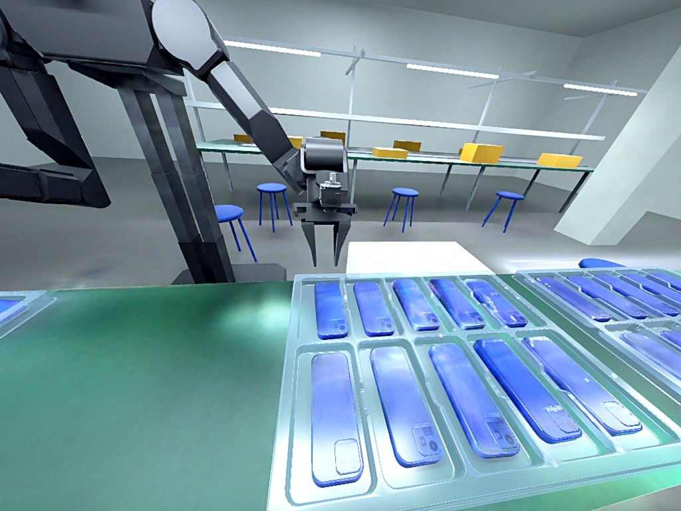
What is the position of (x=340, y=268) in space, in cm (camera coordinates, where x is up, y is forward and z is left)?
(-11.2, 175.4, -0.3)

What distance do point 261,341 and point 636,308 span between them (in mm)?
746

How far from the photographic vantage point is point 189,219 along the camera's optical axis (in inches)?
32.87

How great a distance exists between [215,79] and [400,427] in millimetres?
758

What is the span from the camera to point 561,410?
0.252m

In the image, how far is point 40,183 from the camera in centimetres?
51.6

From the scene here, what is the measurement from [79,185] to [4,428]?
668 millimetres

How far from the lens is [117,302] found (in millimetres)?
367

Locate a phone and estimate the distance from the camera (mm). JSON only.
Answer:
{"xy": [334, 317], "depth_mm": 352}

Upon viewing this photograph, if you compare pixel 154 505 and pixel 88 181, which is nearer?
pixel 154 505

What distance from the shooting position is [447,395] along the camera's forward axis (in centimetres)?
26.7

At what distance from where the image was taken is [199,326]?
1.105ft

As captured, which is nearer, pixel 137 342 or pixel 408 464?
pixel 408 464

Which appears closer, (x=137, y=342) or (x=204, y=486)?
(x=204, y=486)

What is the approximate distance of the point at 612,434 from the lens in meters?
0.241

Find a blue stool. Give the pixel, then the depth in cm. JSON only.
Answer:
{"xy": [221, 209], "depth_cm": 150.9}

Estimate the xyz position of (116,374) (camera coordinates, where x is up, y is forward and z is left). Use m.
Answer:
(-0.157, 0.268, 0.295)

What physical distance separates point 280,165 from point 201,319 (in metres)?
0.444

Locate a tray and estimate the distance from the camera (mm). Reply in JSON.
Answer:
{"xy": [613, 342], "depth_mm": 344}

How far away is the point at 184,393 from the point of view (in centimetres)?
25.5
